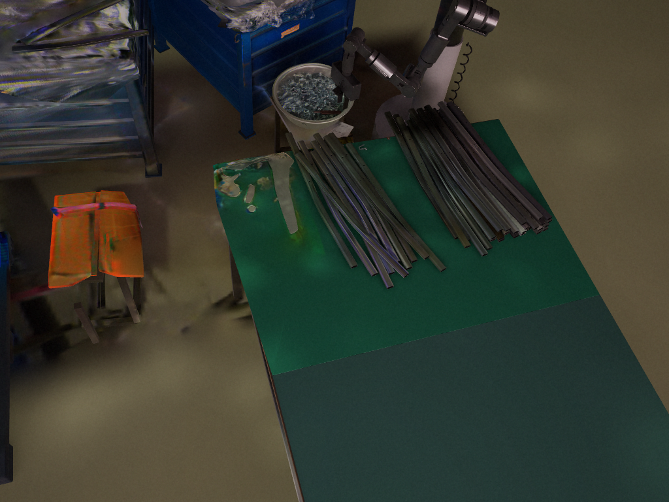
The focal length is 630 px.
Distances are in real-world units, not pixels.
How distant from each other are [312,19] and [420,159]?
3.846 ft

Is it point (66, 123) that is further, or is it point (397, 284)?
point (66, 123)

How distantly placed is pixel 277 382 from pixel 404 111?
192.2cm

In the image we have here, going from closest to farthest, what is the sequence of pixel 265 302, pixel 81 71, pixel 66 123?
pixel 265 302
pixel 81 71
pixel 66 123

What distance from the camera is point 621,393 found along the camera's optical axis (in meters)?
2.23

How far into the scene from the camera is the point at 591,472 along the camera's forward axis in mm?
2074

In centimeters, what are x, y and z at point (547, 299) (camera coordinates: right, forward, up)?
(82.1, 241.8, -18.7)

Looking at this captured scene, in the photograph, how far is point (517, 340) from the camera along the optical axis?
2311mm

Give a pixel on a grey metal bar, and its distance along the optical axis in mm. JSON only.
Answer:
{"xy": [373, 221], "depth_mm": 2522}

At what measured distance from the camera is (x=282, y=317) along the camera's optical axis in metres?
2.28

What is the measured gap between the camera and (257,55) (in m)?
3.24

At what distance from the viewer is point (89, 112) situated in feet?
9.94

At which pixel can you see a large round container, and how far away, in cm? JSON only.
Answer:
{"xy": [325, 71], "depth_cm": 303.7}

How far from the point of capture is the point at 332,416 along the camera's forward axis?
2.10 meters

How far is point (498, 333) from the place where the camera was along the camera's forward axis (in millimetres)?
2320

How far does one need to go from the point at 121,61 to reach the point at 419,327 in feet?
5.75

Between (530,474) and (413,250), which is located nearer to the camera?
(530,474)

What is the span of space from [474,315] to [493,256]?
0.943ft

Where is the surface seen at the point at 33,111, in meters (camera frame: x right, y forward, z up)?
(-1.424, 2.972, 0.660)
